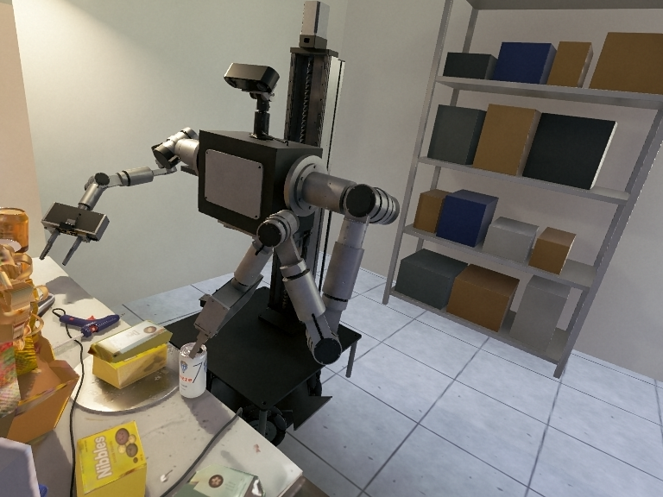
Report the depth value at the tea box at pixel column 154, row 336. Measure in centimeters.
The tea box at pixel column 154, row 336 sits about 89.1 cm away.
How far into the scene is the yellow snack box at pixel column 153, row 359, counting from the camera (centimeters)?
That's 89.6 cm.
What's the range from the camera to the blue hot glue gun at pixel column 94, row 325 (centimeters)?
The depth is 102.8 cm.
